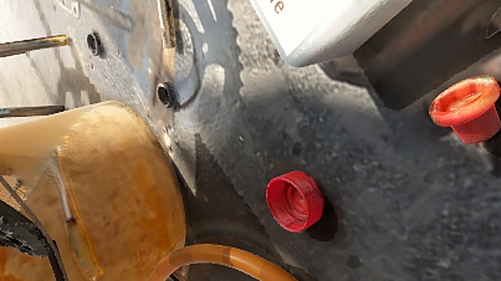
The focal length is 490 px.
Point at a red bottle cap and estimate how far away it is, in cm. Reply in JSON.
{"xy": [284, 198], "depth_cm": 37.9}
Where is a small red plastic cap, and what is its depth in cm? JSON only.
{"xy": [474, 115], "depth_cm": 22.1}
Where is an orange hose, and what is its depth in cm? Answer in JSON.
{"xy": [216, 251], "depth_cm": 39.8}
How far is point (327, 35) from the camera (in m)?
0.236
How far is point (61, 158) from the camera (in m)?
0.449
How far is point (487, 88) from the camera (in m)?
0.221
